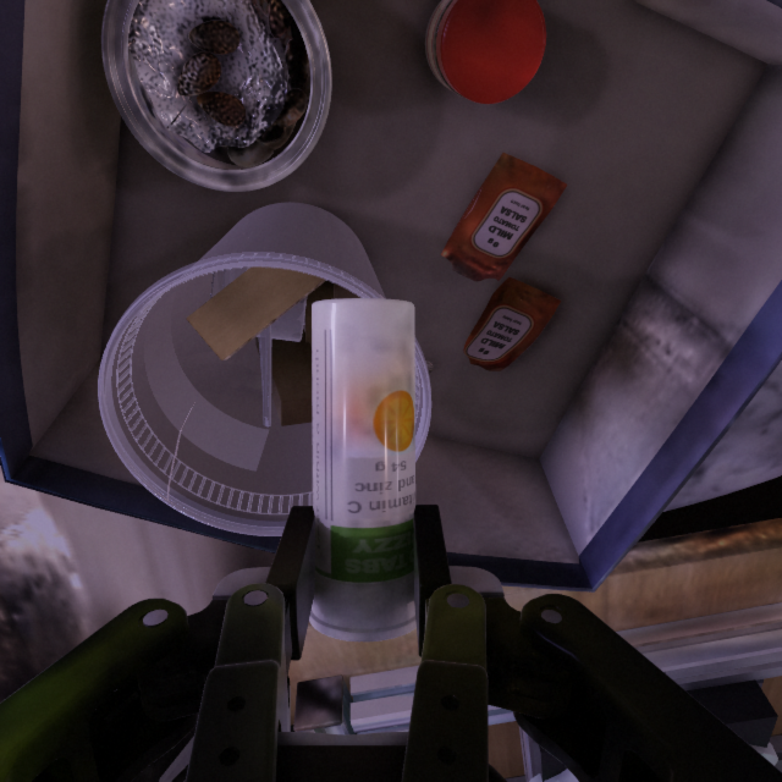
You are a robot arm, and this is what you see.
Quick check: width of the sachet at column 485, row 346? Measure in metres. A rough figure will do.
About 0.04 m, judging by the image.
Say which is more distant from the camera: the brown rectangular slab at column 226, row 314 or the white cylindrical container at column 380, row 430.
The brown rectangular slab is the more distant one.
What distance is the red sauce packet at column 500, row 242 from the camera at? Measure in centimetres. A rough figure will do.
Roughly 33 cm.
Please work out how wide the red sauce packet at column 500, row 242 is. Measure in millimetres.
Looks like 40 mm.
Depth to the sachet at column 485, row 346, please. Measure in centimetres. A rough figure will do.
Around 36 cm.
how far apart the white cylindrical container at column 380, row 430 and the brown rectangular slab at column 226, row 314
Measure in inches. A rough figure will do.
My estimate is 6 in.
